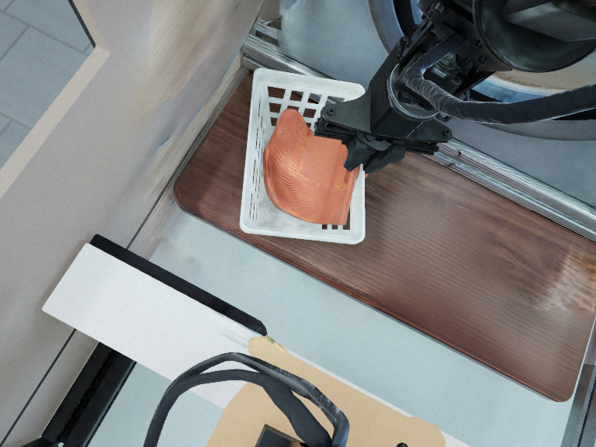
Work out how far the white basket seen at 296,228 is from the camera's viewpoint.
40.7 cm
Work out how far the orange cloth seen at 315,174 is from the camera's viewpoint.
40.2 cm
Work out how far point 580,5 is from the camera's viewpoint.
11.2 cm
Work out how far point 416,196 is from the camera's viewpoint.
45.7 cm
